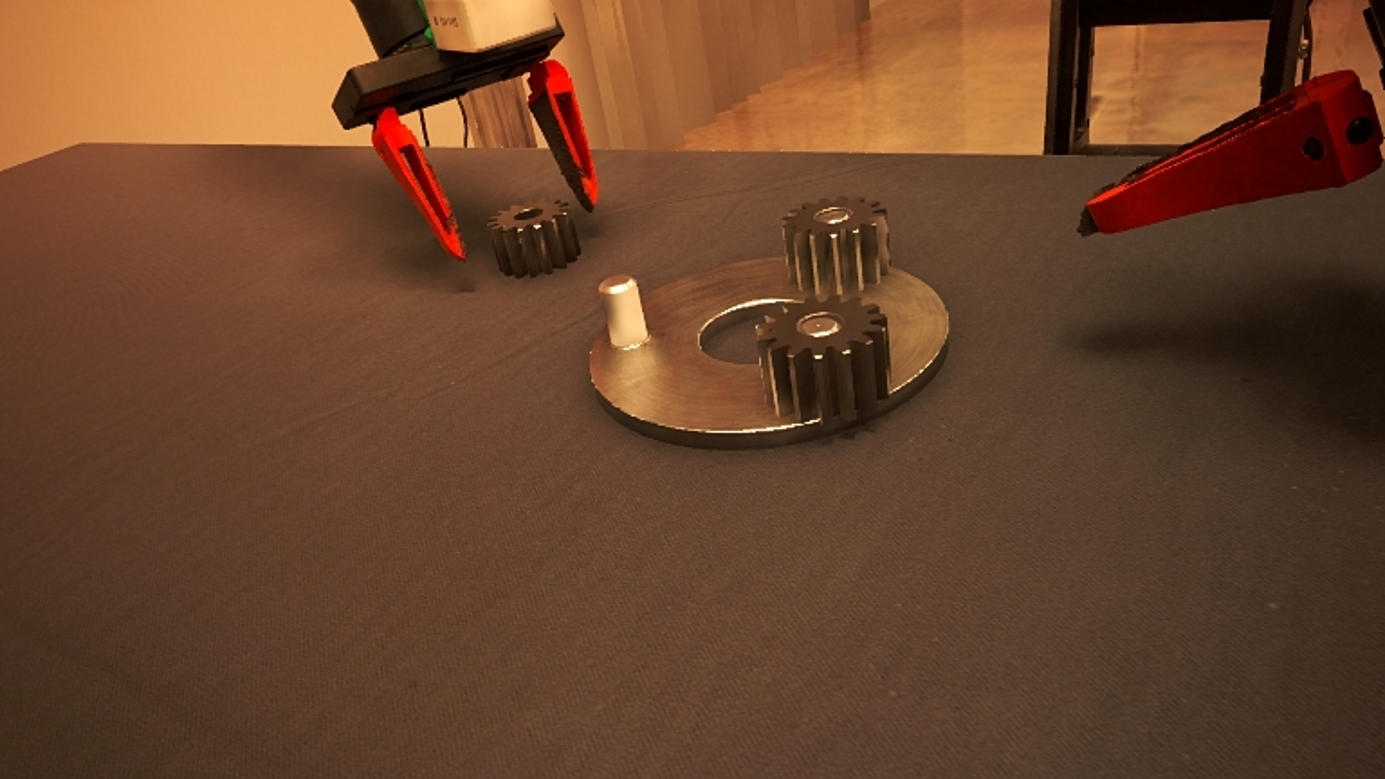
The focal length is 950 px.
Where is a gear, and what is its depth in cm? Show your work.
Position in the image: (513, 238)
Endpoints: (494, 248), (575, 228)
Apparent span = √((575 − 494)² + (248 − 228)²) = 83 px
True span ≈ 4.1 cm
Depth = focal length × true span / apparent span = 950 × 4.1 / 83 = 46.9 cm
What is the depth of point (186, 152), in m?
0.861
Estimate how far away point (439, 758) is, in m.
0.225
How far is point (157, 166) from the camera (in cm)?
83.0
